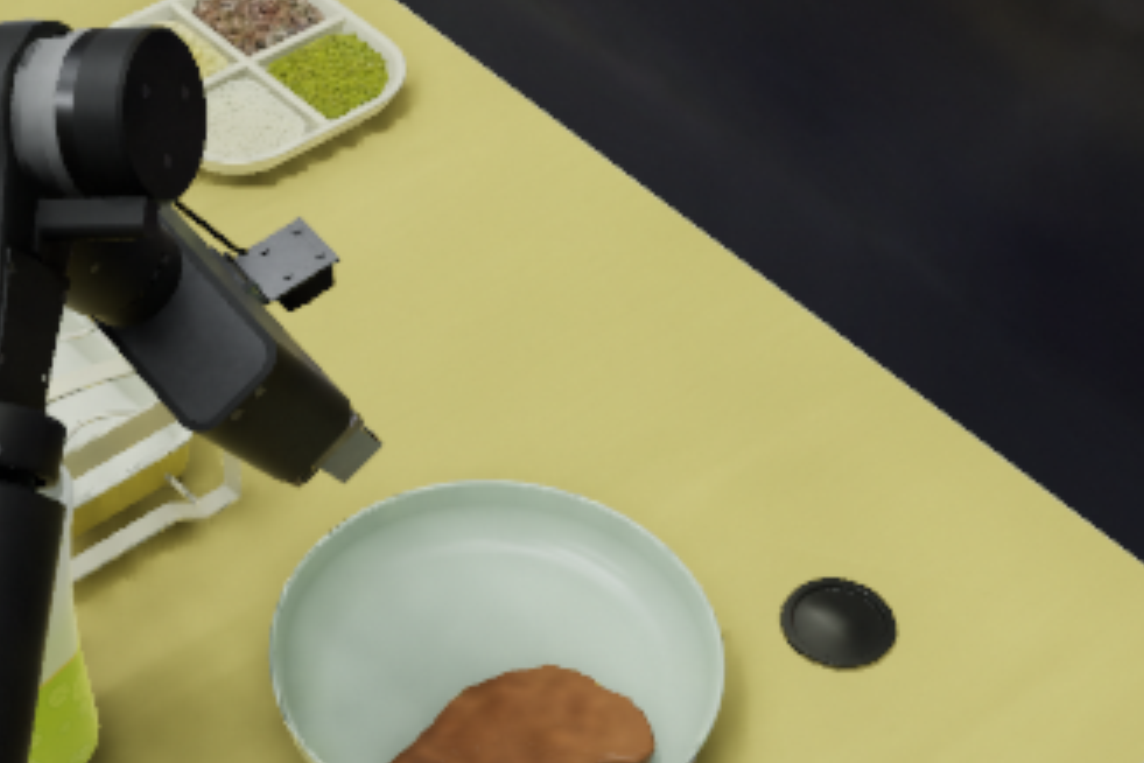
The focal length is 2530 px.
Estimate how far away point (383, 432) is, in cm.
127.0
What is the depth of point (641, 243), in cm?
138.1
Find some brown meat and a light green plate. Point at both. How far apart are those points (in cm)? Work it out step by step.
Brown meat: at (530, 729), depth ≈ 111.3 cm
Light green plate: at (596, 582), depth ≈ 119.4 cm
Offset in the image plane ≈ 6.5 cm
Depth offset = 119.4 − 111.3 = 8.1 cm
Straight-line distance = √(offset in the image plane² + depth offset²) = √(6.5² + 8.1²) = 10.4 cm
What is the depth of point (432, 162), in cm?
142.7
